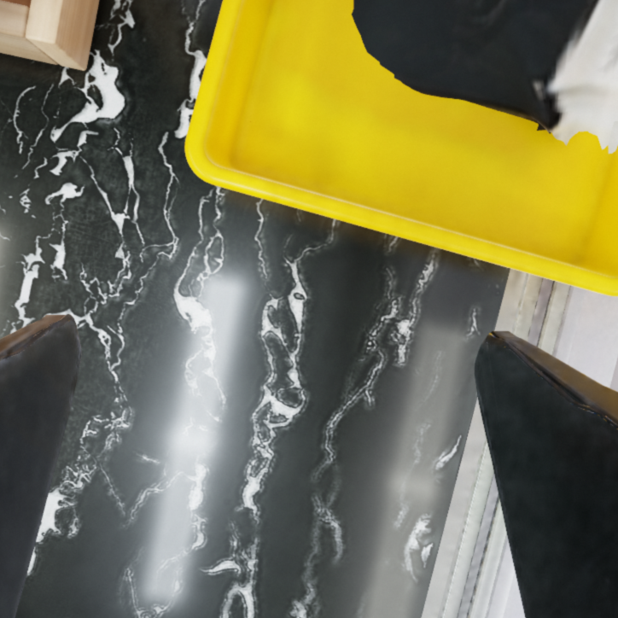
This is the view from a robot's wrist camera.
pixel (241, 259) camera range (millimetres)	416
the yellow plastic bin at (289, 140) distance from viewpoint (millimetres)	408
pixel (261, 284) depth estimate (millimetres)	417
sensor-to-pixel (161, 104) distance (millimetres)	409
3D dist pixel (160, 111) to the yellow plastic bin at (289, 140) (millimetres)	79
